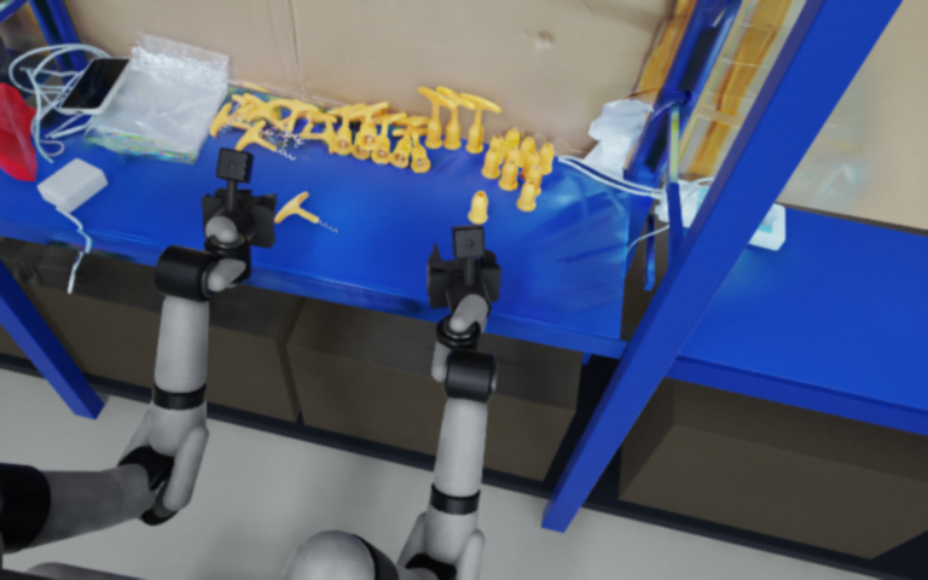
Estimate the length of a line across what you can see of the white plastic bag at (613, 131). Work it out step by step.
True span ≈ 8.6 cm
Endpoints: (591, 122), (635, 141)
Apparent span = √((635 − 591)² + (141 − 122)²) = 48 px
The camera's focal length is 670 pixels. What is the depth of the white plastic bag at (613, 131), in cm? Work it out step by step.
Depth = focal length × true span ÷ apparent span = 670 × 8.6 ÷ 48 = 120.0 cm
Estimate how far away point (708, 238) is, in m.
0.759
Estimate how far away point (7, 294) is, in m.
1.249
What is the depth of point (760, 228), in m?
1.161
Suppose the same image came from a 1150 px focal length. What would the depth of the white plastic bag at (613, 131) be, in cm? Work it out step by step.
Depth = focal length × true span ÷ apparent span = 1150 × 8.6 ÷ 48 = 206.0 cm
